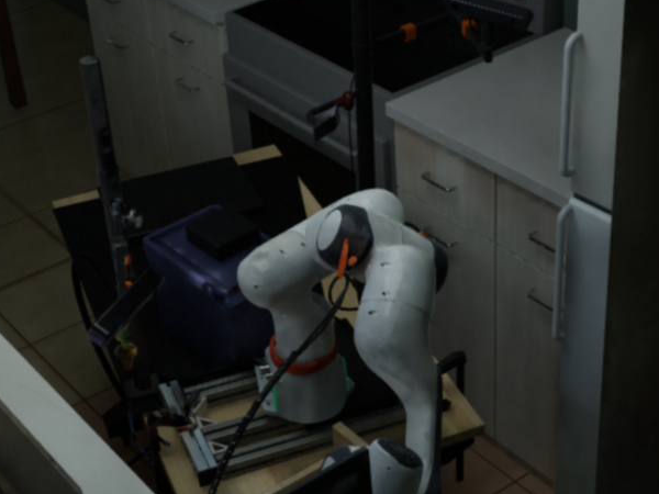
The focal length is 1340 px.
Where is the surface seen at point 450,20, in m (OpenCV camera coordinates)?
(0.250, -0.467, 2.757)

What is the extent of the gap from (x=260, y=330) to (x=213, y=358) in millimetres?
136

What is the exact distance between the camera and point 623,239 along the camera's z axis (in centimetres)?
120.7

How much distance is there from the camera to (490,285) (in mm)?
3280

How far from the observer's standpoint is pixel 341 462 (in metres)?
1.124

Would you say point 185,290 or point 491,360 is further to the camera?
point 491,360

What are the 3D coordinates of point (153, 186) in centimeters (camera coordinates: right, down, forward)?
(-44.2, -15.3, 335.1)

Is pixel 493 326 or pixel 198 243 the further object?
pixel 493 326

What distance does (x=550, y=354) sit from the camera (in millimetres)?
3188

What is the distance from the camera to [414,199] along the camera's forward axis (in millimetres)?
3402

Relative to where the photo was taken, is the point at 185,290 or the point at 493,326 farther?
the point at 493,326

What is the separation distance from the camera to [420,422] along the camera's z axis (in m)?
1.950

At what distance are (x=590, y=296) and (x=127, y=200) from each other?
4.028 feet

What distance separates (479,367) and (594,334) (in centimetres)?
81.6

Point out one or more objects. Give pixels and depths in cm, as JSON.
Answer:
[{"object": "black box", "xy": [224, 231], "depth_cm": 270.9}]

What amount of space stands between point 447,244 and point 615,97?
99.3 cm

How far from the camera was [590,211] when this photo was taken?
8.340ft

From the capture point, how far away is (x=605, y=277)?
101.45 inches
